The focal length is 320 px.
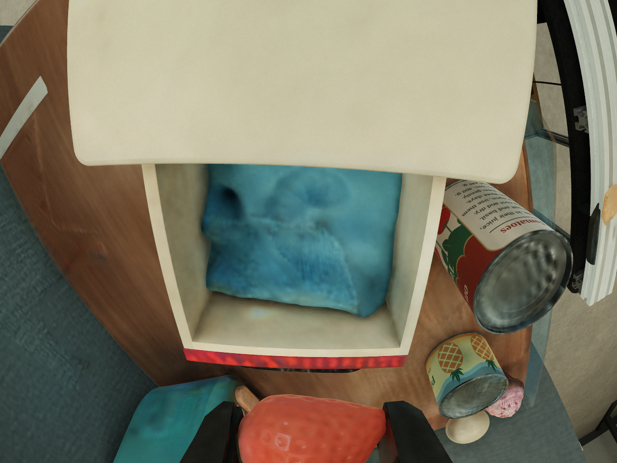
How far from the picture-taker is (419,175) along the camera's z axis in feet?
0.394

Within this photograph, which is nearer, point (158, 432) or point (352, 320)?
point (352, 320)

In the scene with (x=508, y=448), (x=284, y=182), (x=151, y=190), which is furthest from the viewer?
(x=508, y=448)

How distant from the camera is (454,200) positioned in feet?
0.582

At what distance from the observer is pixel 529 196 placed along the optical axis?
0.643 feet

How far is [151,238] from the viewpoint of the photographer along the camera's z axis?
213 mm

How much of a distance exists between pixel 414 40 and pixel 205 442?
125mm

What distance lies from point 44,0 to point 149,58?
0.648 feet

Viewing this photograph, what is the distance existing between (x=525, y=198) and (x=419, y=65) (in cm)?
17.8

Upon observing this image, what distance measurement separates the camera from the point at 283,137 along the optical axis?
0.084 m

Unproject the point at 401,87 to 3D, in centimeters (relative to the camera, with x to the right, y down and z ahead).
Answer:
(2.5, -3.9, 7.7)

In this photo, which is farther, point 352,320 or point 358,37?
point 352,320

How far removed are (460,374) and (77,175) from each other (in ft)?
1.093

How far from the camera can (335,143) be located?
8.5 centimetres

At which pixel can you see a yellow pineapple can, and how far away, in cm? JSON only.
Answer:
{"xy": [454, 374], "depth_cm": 22.0}

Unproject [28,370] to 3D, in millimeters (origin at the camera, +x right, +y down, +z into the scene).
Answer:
(-220, 109, 163)

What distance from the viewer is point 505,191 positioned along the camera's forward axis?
193mm

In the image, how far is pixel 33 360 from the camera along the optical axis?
6.77 inches
